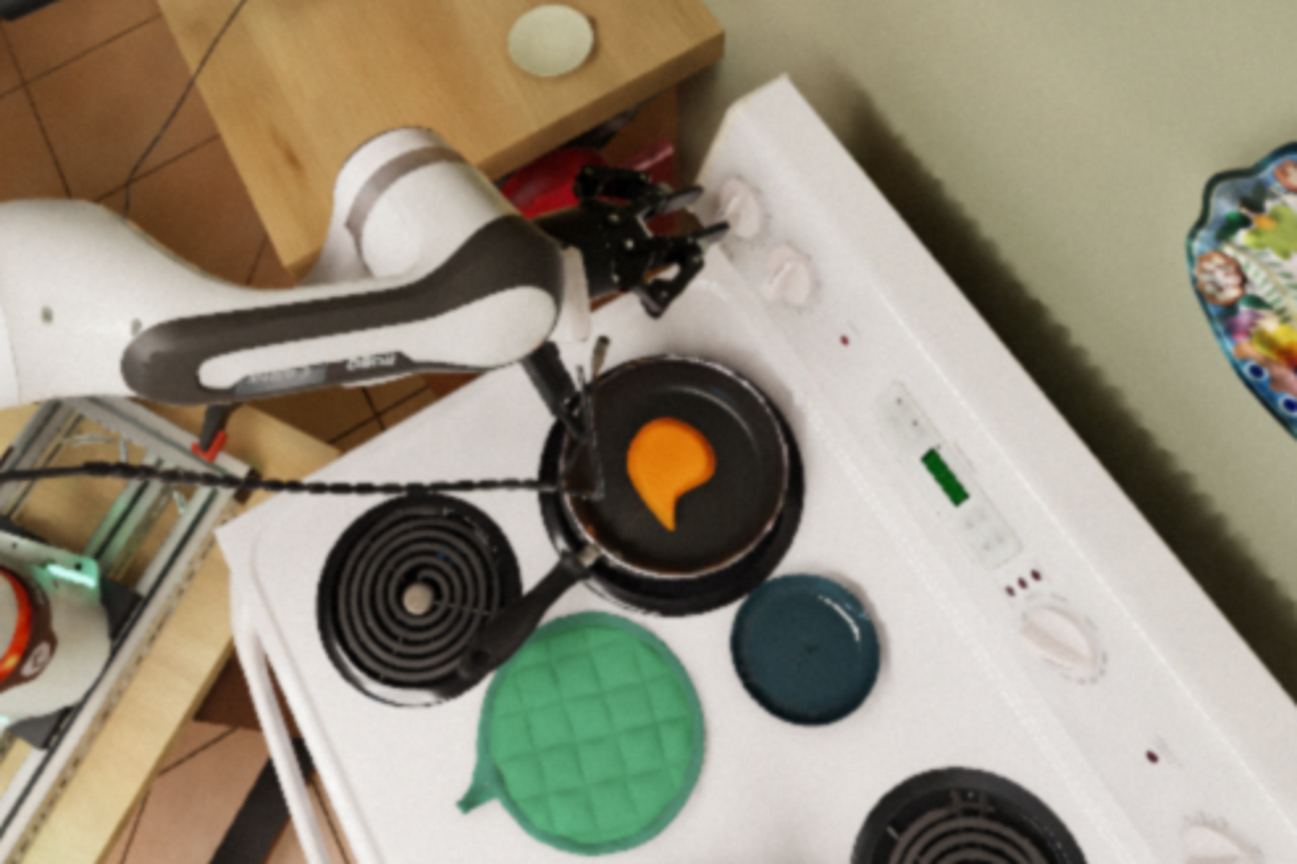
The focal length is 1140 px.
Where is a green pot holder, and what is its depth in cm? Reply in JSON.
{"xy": [628, 757], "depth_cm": 96.6}
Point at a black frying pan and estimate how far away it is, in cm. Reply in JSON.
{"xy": [741, 413], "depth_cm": 106.6}
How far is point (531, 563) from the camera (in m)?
1.048
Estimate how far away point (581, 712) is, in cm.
98.3
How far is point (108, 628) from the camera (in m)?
1.176
